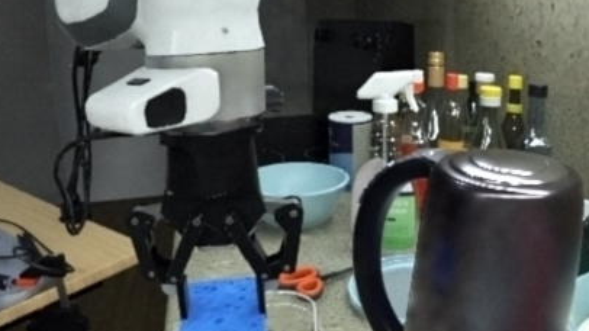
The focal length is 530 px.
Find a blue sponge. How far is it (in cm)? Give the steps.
Location: (219, 320)
Edges: (179, 326), (265, 319)
Size in pixels = sqrt((265 - 179)**2 + (326 - 319)**2) = 86 px
Actual size ~ 7.2 cm
Distance from the camera = focal length * actual size / size in pixels = 530 * 7.2 / 86 = 44.4 cm
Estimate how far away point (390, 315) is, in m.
0.525
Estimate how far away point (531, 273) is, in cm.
34.7
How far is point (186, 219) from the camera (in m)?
0.406
